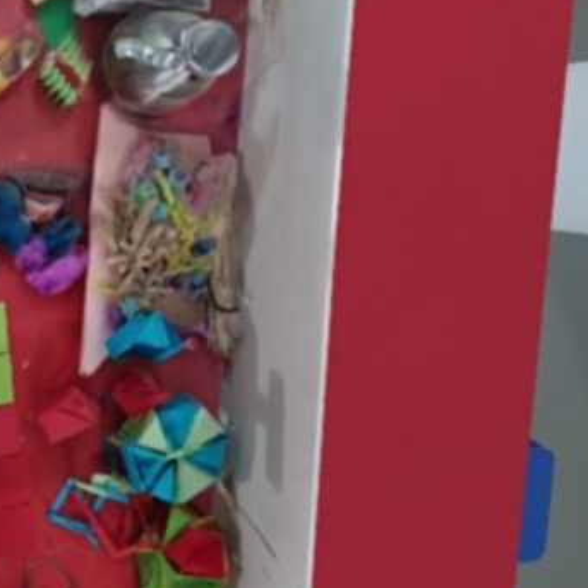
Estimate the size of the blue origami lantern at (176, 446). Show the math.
True span ≈ 16.9 cm
Edge pixels: (120, 483), (216, 421)
Apparent span = √((216 − 120)² + (483 − 421)²) = 114 px
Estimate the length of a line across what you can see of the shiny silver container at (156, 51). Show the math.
True span ≈ 14.4 cm
Edge pixels: (144, 10), (173, 109)
Apparent span = √((173 − 144)² + (109 − 10)²) = 103 px
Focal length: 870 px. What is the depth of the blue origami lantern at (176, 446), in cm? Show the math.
Depth = focal length × true span / apparent span = 870 × 16.9 / 114 = 129.0 cm
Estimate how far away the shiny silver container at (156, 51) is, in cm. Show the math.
Depth = focal length × true span / apparent span = 870 × 14.4 / 103 = 121.6 cm
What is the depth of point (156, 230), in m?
1.261
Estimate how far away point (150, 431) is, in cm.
126.8
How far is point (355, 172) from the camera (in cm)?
146.0
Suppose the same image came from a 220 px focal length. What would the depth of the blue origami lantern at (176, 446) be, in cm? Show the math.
Depth = focal length × true span / apparent span = 220 × 16.9 / 114 = 32.6 cm
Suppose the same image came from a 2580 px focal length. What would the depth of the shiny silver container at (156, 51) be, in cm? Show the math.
Depth = focal length × true span / apparent span = 2580 × 14.4 / 103 = 360.7 cm
